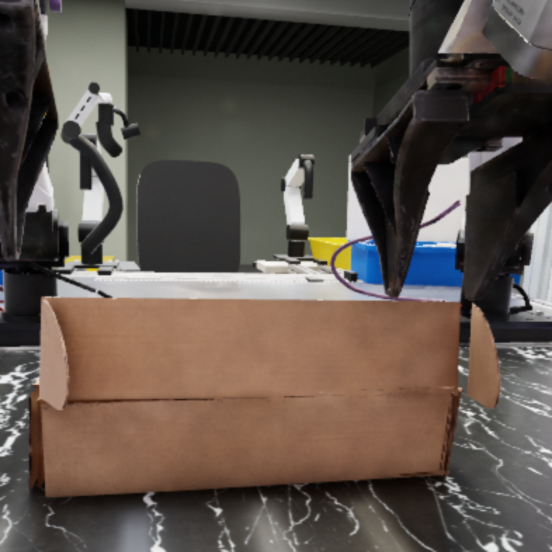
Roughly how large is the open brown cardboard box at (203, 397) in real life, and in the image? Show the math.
Real size ≈ 26.4 cm
Endpoints: (29, 396), (460, 400)
Size in pixels = √((460 − 29)² + (400 − 396)²) = 431 px
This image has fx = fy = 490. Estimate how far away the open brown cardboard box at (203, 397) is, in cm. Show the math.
Depth = focal length × real size ÷ size in pixels = 490 × 26.4 ÷ 431 = 30.0 cm
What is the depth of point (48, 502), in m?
0.288
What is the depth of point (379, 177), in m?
0.274
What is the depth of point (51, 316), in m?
0.267
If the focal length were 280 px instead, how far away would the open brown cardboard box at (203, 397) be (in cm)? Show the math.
Depth = focal length × real size ÷ size in pixels = 280 × 26.4 ÷ 431 = 17.2 cm
